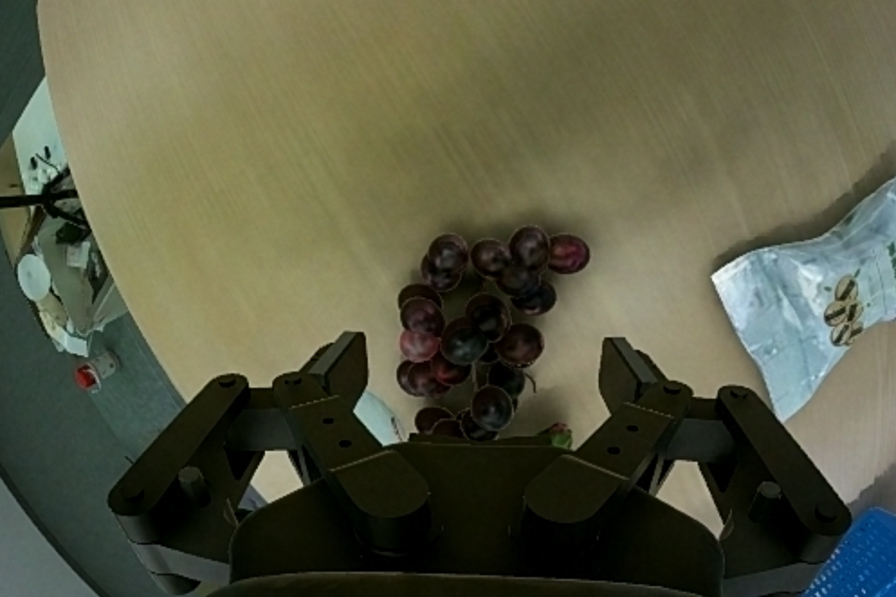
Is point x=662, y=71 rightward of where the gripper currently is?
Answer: yes
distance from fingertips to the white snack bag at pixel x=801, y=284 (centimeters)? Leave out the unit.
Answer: 17.8
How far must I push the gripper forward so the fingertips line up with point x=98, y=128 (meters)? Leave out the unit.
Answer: 0.052
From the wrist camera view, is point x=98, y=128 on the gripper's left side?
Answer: yes
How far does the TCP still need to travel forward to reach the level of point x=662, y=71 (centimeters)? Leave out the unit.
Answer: 5.8
